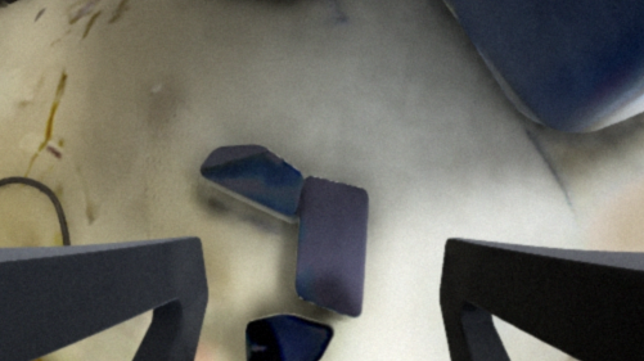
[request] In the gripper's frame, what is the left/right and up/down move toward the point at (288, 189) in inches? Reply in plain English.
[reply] 0.4 in left and 0.2 in up.
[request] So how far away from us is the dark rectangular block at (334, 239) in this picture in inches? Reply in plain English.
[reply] 4.2 in or so.
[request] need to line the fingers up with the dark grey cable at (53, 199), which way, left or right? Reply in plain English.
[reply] Left, judging by the image.
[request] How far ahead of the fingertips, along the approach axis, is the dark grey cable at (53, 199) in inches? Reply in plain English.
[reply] 1.5 in ahead.
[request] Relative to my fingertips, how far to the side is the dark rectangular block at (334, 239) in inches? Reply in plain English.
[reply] From here, 0.1 in right.
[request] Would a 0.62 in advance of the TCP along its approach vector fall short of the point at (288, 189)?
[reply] Yes
